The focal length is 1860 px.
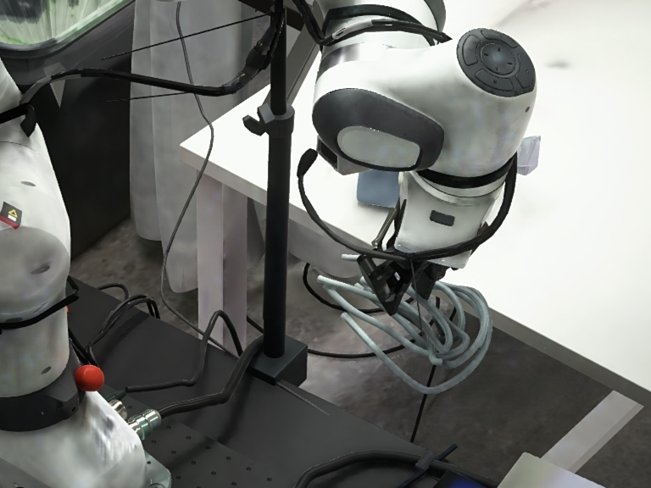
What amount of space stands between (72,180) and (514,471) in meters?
1.599

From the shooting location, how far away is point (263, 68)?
5.360 ft

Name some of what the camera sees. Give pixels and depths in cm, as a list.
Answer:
- black cable (236,374): 194.3 cm
- coiled grey cable (409,313): 175.8 cm

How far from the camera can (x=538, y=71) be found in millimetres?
2484

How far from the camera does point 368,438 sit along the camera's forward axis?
1.941 m

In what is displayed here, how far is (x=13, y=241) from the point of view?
150.4 cm

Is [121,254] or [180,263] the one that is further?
[121,254]

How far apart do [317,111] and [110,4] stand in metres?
1.552

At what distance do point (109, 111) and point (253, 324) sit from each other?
438 mm

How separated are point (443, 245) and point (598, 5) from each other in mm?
1138

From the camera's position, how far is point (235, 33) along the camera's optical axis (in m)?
2.868

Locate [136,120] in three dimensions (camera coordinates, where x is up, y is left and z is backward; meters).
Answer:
(0.201, 0.308, -3.031)

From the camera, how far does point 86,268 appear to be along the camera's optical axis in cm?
327.8

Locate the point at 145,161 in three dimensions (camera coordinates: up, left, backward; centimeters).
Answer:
(13.7, 29.8, -307.5)

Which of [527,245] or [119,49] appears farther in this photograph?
[119,49]

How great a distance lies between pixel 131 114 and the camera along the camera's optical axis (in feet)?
9.967

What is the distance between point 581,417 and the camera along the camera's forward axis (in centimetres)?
302.9

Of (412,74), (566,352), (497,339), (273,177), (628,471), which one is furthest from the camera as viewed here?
(497,339)
